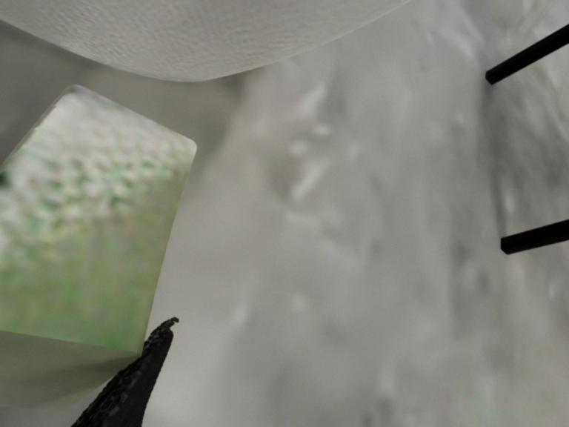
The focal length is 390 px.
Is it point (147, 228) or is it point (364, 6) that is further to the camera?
point (364, 6)

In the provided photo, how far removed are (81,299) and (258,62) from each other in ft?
0.791

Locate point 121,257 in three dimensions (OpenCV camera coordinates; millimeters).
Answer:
(-59, 16, 143)

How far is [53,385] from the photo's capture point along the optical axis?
158 millimetres

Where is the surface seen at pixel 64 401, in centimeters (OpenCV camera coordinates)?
(-10.0, 8.5, 17.9)

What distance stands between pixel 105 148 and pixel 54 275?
0.196ft

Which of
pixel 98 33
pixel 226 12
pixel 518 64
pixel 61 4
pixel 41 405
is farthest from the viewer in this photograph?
pixel 518 64

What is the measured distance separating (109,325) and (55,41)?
28.5 centimetres

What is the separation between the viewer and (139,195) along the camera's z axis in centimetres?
16.2

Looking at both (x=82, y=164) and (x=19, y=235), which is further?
(x=82, y=164)

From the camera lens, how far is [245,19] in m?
0.236

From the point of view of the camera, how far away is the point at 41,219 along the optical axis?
13.3 cm

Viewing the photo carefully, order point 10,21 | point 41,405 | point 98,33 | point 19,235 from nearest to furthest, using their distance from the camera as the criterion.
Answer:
point 19,235
point 41,405
point 98,33
point 10,21

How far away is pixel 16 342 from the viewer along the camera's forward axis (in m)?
0.118

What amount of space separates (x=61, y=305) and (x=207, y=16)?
186 mm

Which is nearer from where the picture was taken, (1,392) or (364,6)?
(1,392)

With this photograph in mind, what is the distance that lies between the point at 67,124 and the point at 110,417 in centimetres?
11.2

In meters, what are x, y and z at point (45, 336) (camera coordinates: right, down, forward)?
(-0.070, 0.036, 0.116)

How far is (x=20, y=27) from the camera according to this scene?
0.308 meters

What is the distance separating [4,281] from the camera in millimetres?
117

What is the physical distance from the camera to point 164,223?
0.162m

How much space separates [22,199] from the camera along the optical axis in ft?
0.435

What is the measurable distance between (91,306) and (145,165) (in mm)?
67
